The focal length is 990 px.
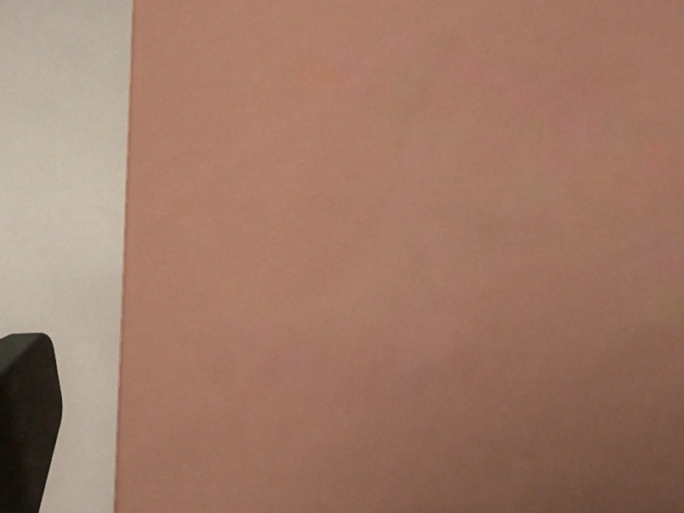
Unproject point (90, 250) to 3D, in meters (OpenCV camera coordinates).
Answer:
(-0.048, -0.001, 0.188)

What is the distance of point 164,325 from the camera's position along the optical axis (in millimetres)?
78

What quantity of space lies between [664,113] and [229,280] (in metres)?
0.038

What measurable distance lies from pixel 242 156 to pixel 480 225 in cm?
2.0

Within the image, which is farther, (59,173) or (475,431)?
(59,173)

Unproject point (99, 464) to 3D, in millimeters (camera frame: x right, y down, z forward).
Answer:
(-43, 37, 177)

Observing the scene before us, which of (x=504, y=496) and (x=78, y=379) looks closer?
(x=504, y=496)

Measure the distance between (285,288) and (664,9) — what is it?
4.0cm

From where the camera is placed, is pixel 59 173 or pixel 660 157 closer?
pixel 660 157

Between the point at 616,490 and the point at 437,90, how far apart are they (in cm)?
3.5

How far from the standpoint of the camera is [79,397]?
0.180 metres

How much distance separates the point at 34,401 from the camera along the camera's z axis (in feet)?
0.330

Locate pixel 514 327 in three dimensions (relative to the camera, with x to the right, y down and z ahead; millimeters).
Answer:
(13, 6, 77)

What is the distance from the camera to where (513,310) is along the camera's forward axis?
3.04 inches

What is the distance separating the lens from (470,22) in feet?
0.275

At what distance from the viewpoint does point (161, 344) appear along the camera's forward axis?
7.7 centimetres

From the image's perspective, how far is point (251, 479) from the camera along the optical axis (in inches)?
2.92

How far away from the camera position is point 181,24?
8.5cm

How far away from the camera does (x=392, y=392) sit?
76mm

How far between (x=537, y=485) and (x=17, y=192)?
5.69 inches

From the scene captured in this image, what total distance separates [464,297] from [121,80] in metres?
0.138
